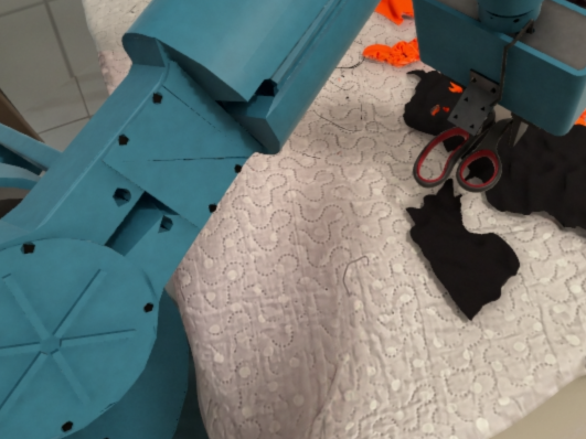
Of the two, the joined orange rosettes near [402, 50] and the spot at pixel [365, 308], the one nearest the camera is the spot at pixel [365, 308].
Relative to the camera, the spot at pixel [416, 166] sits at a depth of 19.0 inches.
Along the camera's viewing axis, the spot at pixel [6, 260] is 6.5 inches out.
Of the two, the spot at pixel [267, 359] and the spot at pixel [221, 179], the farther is the spot at pixel [267, 359].
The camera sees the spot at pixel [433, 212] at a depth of 20.5 inches.
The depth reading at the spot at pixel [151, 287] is 7.8 inches.
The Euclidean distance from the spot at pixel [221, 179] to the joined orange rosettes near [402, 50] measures 19.8 inches.
